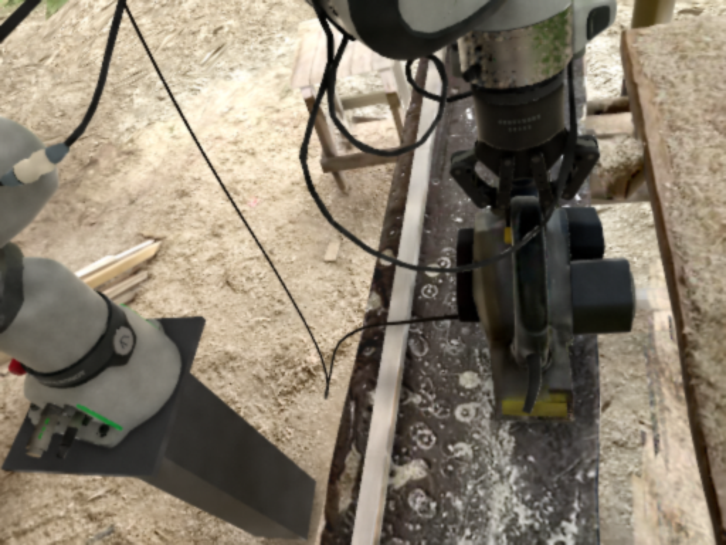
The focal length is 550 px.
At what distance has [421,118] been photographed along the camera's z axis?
0.922 metres

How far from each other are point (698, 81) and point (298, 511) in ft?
3.643

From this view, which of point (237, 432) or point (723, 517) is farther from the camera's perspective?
point (237, 432)

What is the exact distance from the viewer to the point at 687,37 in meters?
0.890

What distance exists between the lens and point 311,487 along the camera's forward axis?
1.294 m

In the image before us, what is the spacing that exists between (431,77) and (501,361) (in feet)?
1.922

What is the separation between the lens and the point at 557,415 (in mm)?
569

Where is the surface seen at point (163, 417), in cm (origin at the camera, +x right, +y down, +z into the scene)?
(-26.0, 18.9, 71.8)

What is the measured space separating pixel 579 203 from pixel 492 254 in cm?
24.3

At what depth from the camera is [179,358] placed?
0.765m

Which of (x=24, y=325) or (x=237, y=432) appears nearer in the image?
(x=24, y=325)

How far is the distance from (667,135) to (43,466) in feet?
3.216

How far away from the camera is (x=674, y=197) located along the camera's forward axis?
0.740m

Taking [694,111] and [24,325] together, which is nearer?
[24,325]

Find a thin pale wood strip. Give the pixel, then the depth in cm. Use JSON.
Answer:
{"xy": [367, 511], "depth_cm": 57.9}

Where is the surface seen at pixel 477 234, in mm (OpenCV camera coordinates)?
(127, -42, 612)

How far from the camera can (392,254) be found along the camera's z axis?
2.627 feet

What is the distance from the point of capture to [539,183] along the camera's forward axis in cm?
51.9

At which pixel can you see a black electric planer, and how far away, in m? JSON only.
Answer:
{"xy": [542, 290], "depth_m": 0.509}
